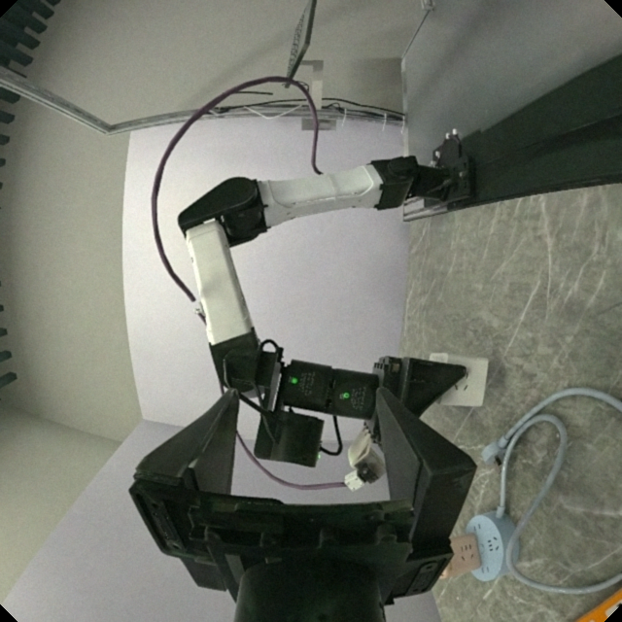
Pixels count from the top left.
- Estimate how far from the lens point (240, 175) is.
[A] 15.2 inches
[B] 7.8 inches
[C] 3.9 inches
[D] 29.9 inches
- [D]
- Is point (616, 393) located more distant from the camera compared to the white cube plug at (463, 396)?
[A] Yes
[B] No
- [B]
- Find the real distance, not the image one, between the light blue plug at (494, 449) and the white cube plug at (463, 396).
[A] 3.6 inches
[B] 1.8 inches
[C] 7.3 inches
[D] 14.7 inches
- [A]
- What's the z-distance of point (447, 205) from the camera?
[A] 33.5 inches
[B] 19.8 inches
- [B]
- How far back from the lens is the light blue plug at (494, 449)?
[A] 3.8 inches
[B] 11.4 inches
[C] 19.7 inches
[D] 6.6 inches
- [B]
- Tell me the distance from the camera to point (224, 157).
[A] 29.4 inches
[B] 16.5 inches
[C] 9.2 inches
- [A]
